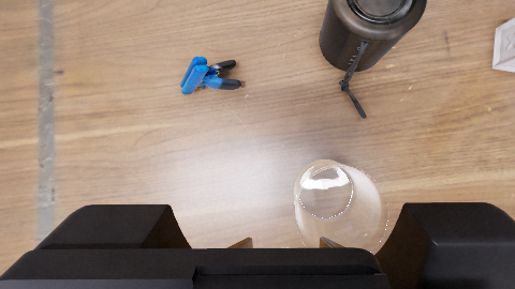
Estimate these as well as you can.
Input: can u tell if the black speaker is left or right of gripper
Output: Right
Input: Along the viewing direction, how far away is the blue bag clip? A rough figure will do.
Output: 25 cm
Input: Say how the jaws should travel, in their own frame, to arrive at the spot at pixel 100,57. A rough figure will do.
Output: 23 cm to the left, 7 cm up, 21 cm forward
